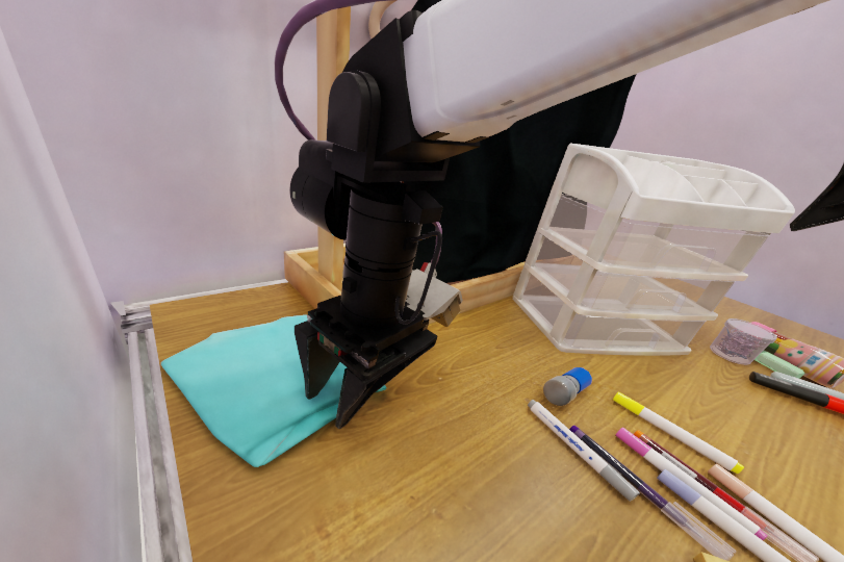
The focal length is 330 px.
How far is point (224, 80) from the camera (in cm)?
44.0
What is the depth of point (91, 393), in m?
0.311
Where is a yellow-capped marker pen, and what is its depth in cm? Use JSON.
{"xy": [723, 457], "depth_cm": 34.9}
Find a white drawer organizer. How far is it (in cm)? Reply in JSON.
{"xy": [688, 240], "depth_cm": 42.3}
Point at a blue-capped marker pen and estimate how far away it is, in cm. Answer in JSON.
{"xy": [711, 513], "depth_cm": 29.5}
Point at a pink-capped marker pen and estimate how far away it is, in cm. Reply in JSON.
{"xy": [663, 465], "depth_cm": 33.3}
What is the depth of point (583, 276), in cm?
46.2
